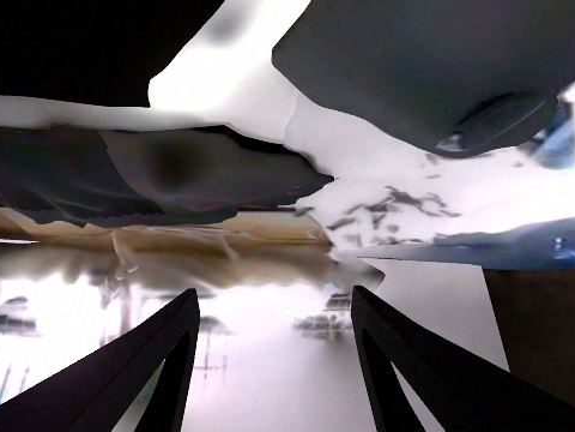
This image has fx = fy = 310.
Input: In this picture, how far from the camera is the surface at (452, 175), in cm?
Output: The surface at (452, 175) sits 62.0cm from the camera.
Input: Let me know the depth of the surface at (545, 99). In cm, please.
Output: Relative to the camera, the surface at (545, 99) sits at a depth of 43.2cm.
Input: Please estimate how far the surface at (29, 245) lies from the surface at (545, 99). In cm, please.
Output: The vector from the surface at (29, 245) to the surface at (545, 99) has a length of 115.3cm.
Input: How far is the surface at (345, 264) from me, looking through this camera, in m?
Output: The z-distance from the camera to the surface at (345, 264) is 0.924m.
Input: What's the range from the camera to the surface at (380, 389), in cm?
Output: From the viewpoint of this photo, the surface at (380, 389) is 9.4cm away.
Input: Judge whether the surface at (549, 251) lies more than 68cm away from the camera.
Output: yes
